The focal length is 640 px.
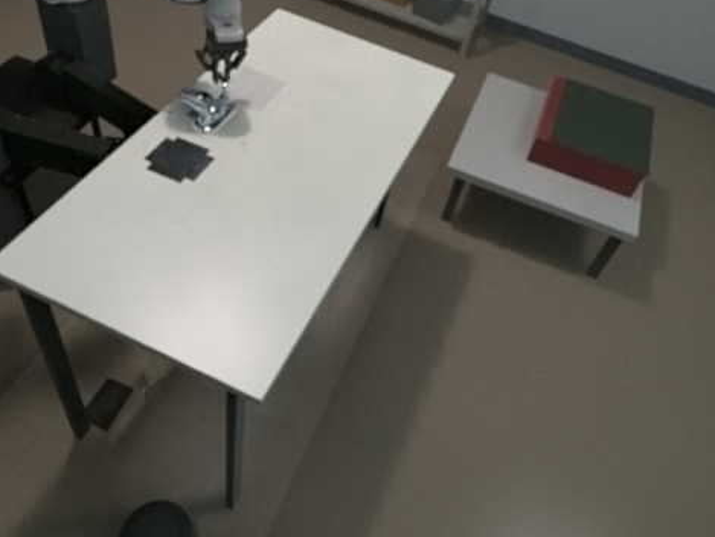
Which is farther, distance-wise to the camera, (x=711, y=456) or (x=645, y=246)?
(x=645, y=246)

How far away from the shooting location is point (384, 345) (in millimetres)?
2154

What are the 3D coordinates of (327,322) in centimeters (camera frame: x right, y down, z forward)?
(-10.2, 17.7, 217.4)

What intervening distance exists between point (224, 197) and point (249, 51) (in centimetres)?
59.8

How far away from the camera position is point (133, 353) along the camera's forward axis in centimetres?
200.2

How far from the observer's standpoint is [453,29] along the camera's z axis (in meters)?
3.270

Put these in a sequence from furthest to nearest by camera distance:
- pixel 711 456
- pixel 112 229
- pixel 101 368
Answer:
1. pixel 711 456
2. pixel 101 368
3. pixel 112 229

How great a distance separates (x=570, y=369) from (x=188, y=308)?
143.1 centimetres

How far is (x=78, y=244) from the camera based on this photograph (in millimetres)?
1325

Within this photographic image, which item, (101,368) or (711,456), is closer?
(101,368)

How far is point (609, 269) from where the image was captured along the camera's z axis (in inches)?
99.29

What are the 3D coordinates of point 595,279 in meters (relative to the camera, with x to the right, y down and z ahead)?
(0.914, 0.041, 2.476)

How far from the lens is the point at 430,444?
196.8 cm

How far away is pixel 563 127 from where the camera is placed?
2.329 metres

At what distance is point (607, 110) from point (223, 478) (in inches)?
74.36

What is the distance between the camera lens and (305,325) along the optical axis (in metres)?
1.291

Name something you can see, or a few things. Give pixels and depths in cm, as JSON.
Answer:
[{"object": "chrome faucet", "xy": [201, 102], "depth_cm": 158.0}]

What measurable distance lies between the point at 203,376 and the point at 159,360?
0.860 meters
